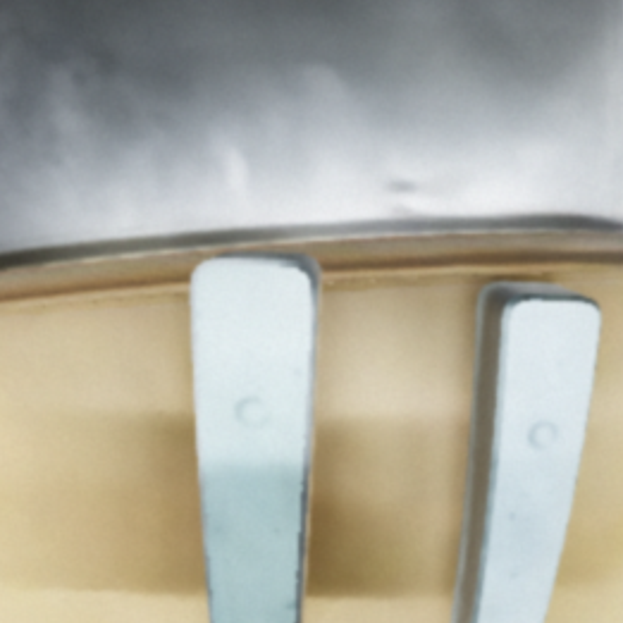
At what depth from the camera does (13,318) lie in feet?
0.532

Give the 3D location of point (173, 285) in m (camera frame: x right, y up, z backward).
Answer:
(-0.036, 0.007, -0.168)

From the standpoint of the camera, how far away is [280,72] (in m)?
0.197

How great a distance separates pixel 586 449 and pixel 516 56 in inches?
5.02

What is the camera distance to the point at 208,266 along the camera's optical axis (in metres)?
0.133

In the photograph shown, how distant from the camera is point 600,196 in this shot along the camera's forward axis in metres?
0.207

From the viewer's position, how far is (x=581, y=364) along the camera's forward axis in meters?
0.140

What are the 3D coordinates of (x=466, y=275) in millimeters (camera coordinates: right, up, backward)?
(39, 9, -161)

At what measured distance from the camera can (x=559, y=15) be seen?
7.76 inches

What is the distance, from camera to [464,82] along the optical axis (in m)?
0.200

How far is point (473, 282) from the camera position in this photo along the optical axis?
16.0 cm

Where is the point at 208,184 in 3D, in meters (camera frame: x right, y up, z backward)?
(-0.032, 0.040, -0.202)

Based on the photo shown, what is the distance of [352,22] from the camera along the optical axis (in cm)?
19.6
